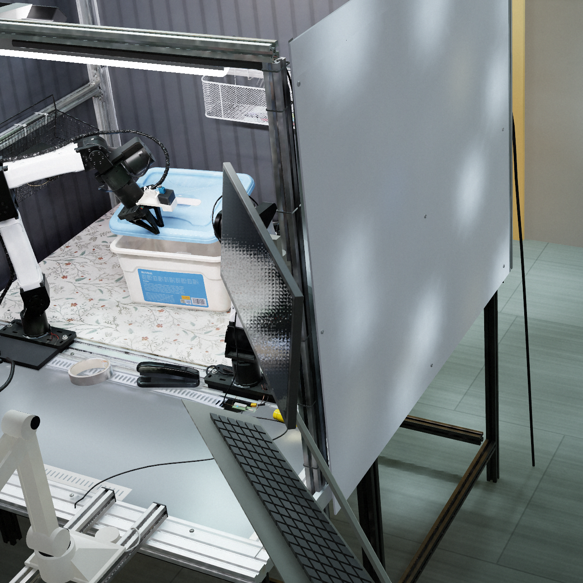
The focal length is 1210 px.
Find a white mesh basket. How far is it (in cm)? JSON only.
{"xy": [246, 119], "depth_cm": 325.6}
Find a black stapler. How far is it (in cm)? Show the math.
Location: (158, 373)
Edge pixels: (139, 374), (199, 374)
Span in the image = 199 - 139 = 60 px
Physical span ≈ 14.1 cm
Distance = focal length × physical span / span in the image = 1210 × 14.1 / 60 = 284.4 cm
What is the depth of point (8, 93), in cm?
325.8
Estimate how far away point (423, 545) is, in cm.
315.1
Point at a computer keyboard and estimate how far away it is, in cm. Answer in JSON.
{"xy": [312, 530], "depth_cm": 182.4}
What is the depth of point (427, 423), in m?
3.60
